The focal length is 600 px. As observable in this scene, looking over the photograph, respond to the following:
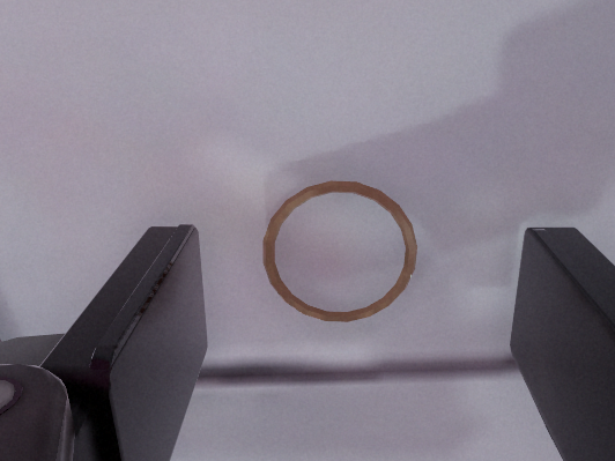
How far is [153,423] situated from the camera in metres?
0.07

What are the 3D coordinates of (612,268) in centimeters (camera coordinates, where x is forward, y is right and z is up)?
(7.2, 3.7, -0.5)

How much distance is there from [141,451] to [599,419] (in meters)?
0.05

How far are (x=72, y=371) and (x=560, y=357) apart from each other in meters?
0.06

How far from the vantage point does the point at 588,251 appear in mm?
76

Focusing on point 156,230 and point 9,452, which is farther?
point 156,230

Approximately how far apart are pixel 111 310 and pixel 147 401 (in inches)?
0.41

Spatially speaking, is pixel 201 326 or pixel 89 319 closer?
pixel 89 319

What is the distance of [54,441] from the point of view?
4.3 cm

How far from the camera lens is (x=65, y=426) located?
0.149 feet

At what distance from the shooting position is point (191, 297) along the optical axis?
84 mm

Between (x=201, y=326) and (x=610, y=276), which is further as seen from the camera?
(x=201, y=326)

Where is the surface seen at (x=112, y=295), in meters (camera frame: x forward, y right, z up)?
(0.067, -0.022, -0.007)

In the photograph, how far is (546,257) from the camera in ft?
0.25

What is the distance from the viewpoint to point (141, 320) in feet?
0.21

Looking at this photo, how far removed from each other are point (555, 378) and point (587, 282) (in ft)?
0.05

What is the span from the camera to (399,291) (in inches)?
3.99
